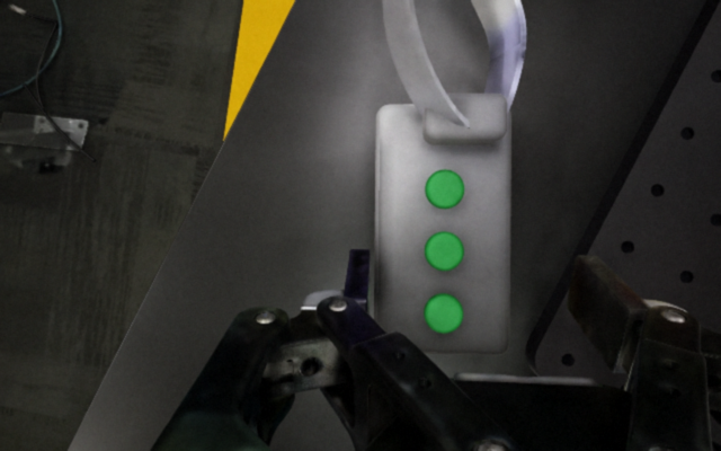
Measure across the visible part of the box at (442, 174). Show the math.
Actual size ~ 4.9 cm
Opposite edges: (375, 172), (511, 178)
Size in the image = sqrt((511 - 375)**2 + (178 - 172)**2) = 136 px
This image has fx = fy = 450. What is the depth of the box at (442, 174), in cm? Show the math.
Distance = focal length * actual size / size in the image = 450 * 4.9 / 136 = 16.2 cm
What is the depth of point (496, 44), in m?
0.166
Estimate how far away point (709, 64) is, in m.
0.180
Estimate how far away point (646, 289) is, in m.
0.180
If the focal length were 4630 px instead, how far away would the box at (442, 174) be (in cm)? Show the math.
Distance = focal length * actual size / size in the image = 4630 * 4.9 / 136 = 166.8 cm
